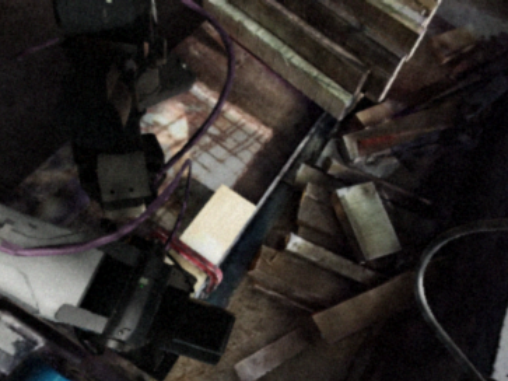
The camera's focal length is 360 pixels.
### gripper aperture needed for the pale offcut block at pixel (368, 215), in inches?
3.1 inches

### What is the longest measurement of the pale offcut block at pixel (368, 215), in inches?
5.2 inches

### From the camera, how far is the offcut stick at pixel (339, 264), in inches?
22.6 inches

